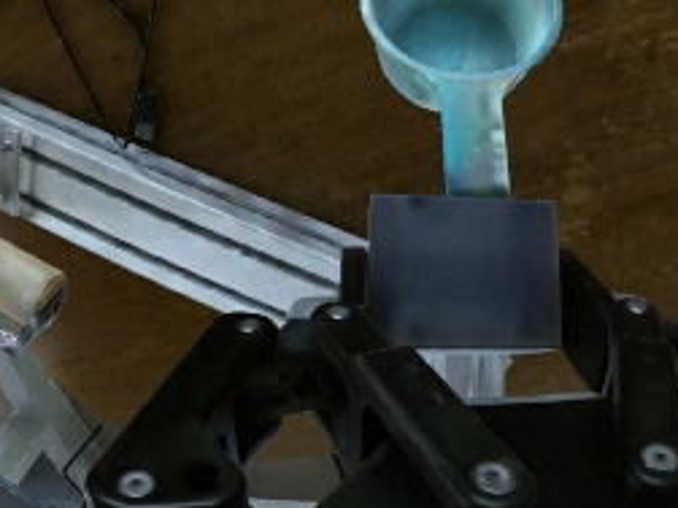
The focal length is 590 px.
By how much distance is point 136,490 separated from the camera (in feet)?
0.242

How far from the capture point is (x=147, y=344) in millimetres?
508

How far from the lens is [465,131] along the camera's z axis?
17.0 centimetres

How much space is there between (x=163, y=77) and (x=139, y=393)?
1.064 feet

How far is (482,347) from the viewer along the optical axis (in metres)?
0.145

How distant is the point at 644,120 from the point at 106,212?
0.363m

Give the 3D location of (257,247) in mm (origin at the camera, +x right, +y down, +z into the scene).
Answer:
(-52, -4, 378)

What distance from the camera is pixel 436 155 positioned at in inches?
14.31

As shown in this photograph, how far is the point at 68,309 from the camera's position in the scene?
1.666 ft

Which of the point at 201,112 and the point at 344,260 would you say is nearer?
the point at 344,260

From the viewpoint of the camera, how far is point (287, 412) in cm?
12.3

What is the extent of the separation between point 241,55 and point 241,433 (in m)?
0.287

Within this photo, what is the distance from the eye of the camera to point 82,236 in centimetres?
40.5

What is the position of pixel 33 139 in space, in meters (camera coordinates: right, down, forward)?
(-0.216, -0.077, 0.369)

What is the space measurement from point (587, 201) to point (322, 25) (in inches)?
8.01

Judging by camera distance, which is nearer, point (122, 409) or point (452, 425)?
point (452, 425)

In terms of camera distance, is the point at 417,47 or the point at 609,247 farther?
the point at 609,247
